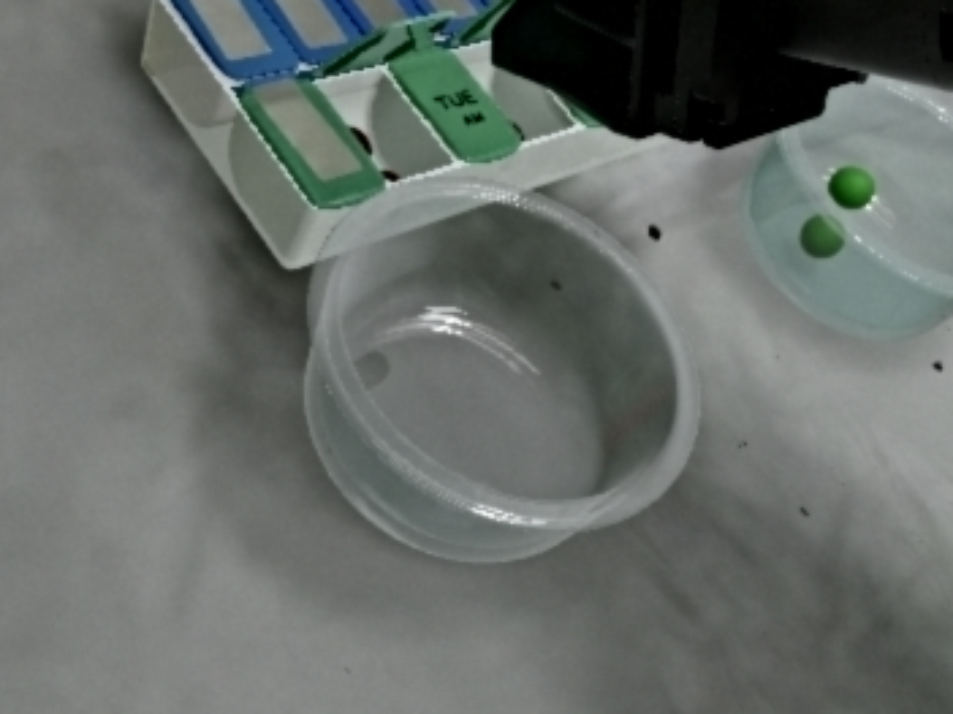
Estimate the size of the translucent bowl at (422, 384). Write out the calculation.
Physical size ≈ 10.1 cm
Edges: (307, 369), (697, 369)
Apparent size = 697 − 307 = 390 px
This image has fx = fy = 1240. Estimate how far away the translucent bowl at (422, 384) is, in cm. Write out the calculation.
Depth = focal length × physical size / apparent size = 1240 × 10.1 / 390 = 32.1 cm
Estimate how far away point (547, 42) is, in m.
0.356
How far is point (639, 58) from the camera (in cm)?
30.8
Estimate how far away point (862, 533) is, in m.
0.381
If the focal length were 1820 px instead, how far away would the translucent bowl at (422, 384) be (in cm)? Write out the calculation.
Depth = focal length × physical size / apparent size = 1820 × 10.1 / 390 = 47.1 cm
